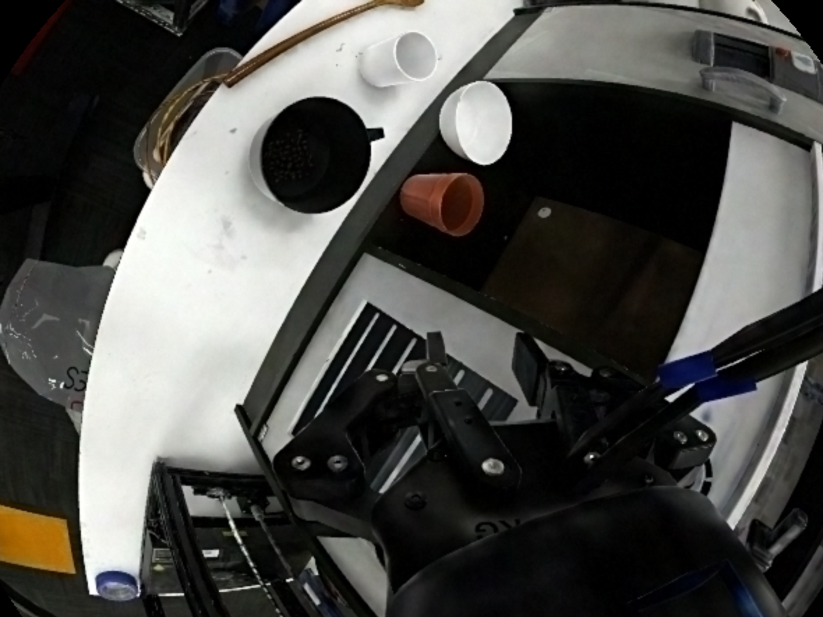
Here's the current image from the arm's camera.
1. What lateral correction lines the TCP up with the white bowl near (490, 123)? No need to be exact. Say it as you would aloud.
seven centimetres right
2. need to line up on the black container near (332, 173), how much each way
No need to be exact. Say it as you would aloud.
fourteen centimetres left and eleven centimetres up
3. left/right distance from the fingertips to the brown wooden spoon
No need to be exact. Say it as you would aloud.
sixteen centimetres left
4. you're the gripper. is the orange cup near (449, 203) less than 20 centimetres from your fingertips?
no
